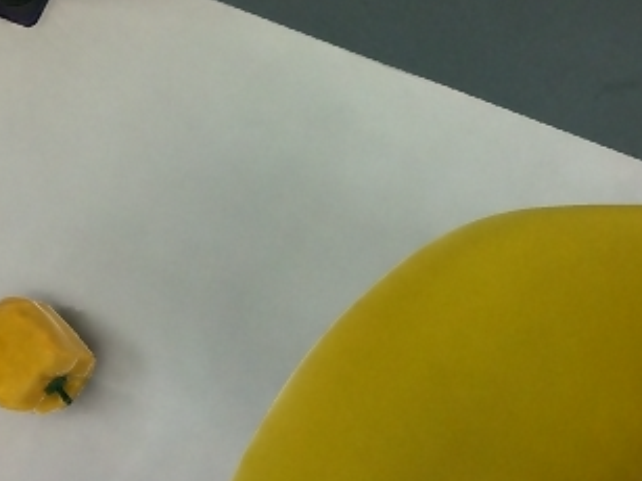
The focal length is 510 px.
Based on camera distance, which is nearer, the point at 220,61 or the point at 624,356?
the point at 624,356

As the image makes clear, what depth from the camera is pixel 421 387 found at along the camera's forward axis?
0.148ft

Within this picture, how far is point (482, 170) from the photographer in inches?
17.52

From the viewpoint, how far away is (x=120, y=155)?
459 millimetres

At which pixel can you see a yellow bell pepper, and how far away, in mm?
[24, 346], 358 mm

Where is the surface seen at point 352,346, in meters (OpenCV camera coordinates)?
(0.003, 0.011, 0.052)

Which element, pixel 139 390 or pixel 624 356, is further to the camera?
pixel 139 390

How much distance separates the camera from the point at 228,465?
15.52 inches

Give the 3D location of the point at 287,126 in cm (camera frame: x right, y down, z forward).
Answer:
(-3.1, -9.9, 46.0)

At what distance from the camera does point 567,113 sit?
1.258 meters

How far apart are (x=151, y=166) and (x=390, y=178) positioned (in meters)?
0.211

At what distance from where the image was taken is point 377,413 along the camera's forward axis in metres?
0.046

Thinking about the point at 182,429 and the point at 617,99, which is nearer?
the point at 182,429

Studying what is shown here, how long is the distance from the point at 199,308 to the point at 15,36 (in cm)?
31.8

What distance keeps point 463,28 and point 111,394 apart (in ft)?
4.030

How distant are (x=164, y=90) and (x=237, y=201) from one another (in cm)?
12.6

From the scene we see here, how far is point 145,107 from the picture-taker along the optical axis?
0.469 meters

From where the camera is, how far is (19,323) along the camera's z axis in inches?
14.39
